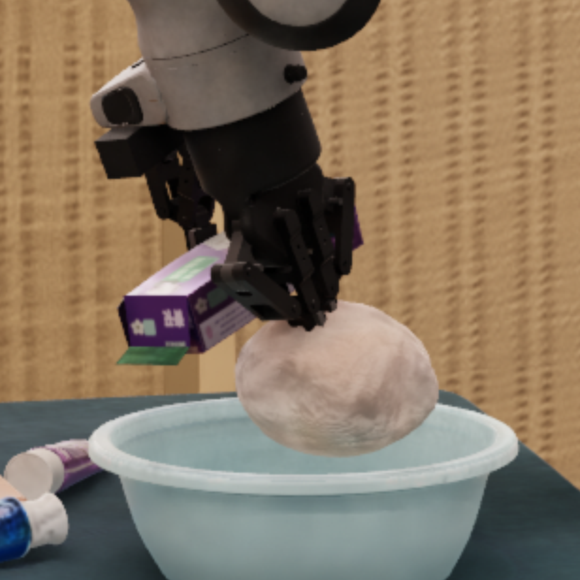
Q: which is nearer, pixel 405,364 or pixel 64,12
[A] pixel 405,364 [B] pixel 64,12
A: [A] pixel 405,364
Q: What's the distance between pixel 72,29 and pixel 405,364?
[A] 1.07 m [B] 0.59 m
A: [A] 1.07 m
Q: How much is the distance from pixel 59,132 to pixel 64,12?
[A] 0.10 m [B] 0.05 m
A: [A] 0.10 m
Q: Farther one, pixel 113,211 or pixel 245,545?
[A] pixel 113,211 [B] pixel 245,545
A: [A] pixel 113,211
